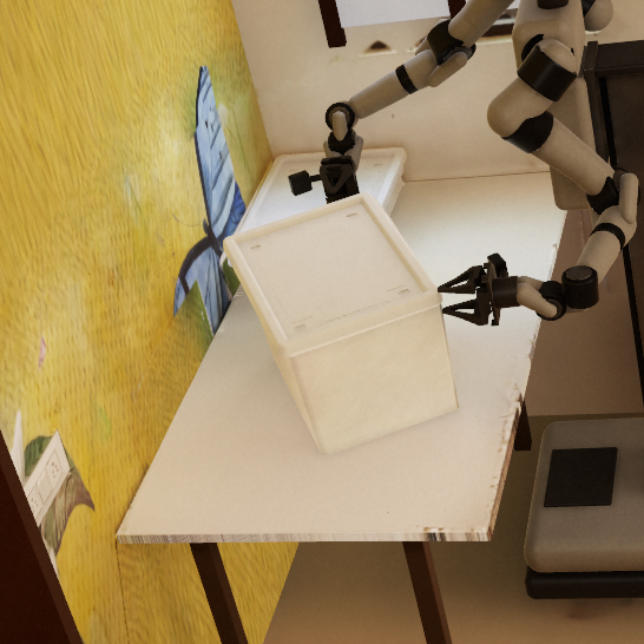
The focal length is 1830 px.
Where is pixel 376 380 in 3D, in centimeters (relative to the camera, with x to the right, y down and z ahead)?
(10.3, 10.9, 342.8)

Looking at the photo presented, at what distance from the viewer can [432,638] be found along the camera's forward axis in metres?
3.521

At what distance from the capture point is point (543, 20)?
11.152 ft

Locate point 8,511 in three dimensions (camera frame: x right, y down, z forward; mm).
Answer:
(-357, 216, 2076)

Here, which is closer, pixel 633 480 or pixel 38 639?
pixel 38 639

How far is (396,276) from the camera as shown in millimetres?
3444

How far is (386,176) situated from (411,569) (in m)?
1.083

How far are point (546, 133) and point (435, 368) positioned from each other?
48.4 centimetres

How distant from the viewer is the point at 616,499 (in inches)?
157.74

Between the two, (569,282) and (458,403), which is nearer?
(569,282)

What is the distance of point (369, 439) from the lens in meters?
3.500

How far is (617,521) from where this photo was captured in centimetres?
394.4

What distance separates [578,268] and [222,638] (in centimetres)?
104.5

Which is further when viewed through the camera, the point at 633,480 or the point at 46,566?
the point at 633,480

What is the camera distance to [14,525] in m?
2.087

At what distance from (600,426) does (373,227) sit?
0.925 meters

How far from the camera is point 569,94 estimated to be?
3464 millimetres
